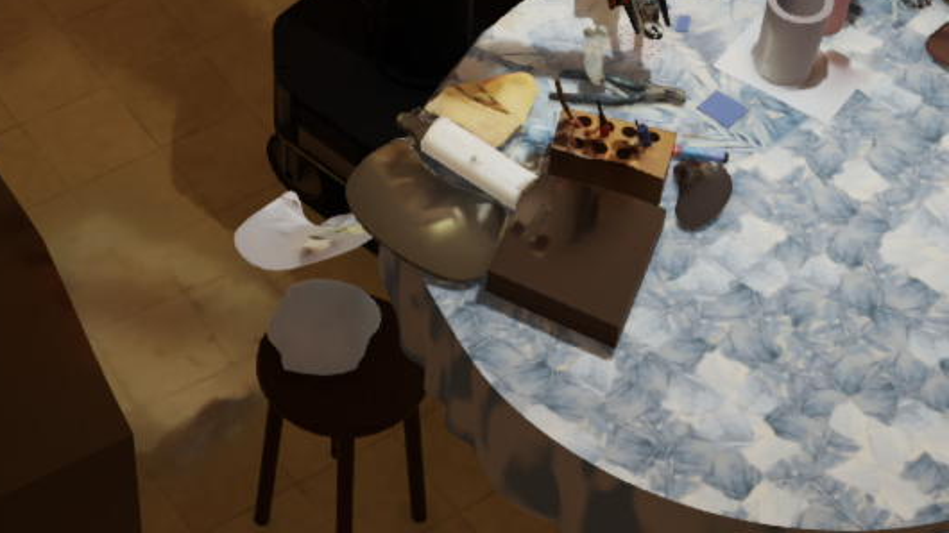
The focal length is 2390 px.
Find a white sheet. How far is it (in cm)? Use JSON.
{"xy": [822, 81], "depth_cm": 375.0}
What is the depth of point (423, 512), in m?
4.056
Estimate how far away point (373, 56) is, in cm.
422.6
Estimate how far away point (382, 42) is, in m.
4.214
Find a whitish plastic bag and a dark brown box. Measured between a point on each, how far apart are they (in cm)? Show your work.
Whitish plastic bag: at (332, 338), depth ~ 366.9 cm
Dark brown box: at (577, 269), depth ~ 342.3 cm
Gap in the image plane ~ 37.4 cm
Depth gap = 366.9 - 342.3 = 24.6 cm
Distance = sqrt(gap in the image plane**2 + depth gap**2) = sqrt(37.4**2 + 24.6**2) = 44.8 cm
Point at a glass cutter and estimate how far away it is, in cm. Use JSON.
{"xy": [597, 58], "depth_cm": 373.7}
